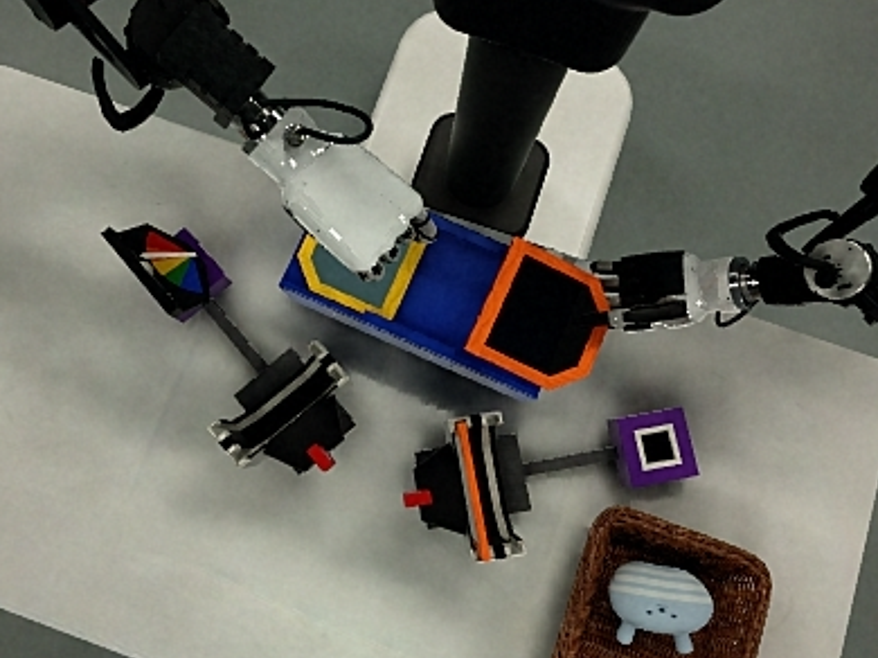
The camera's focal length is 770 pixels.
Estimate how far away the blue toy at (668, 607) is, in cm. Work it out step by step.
Physical size ≈ 10.3 cm
Endpoints: (610, 599), (711, 614)
Apparent size = √((711 − 610)² + (614 − 599)²) = 102 px
Distance = focal length × physical size / apparent size = 770 × 10.3 / 102 = 77.8 cm
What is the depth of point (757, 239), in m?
1.75
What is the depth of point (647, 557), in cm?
86.4
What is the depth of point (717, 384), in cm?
91.0
